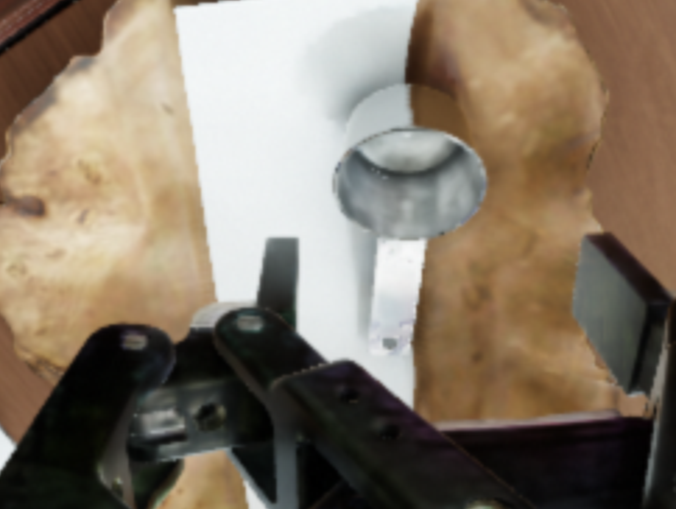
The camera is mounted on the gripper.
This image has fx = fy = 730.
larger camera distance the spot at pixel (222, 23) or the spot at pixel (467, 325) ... spot at pixel (467, 325)
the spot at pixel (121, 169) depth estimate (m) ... 0.253
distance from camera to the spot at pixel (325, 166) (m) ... 0.276
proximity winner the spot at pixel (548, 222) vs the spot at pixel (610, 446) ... spot at pixel (610, 446)
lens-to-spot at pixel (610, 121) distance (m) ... 0.288
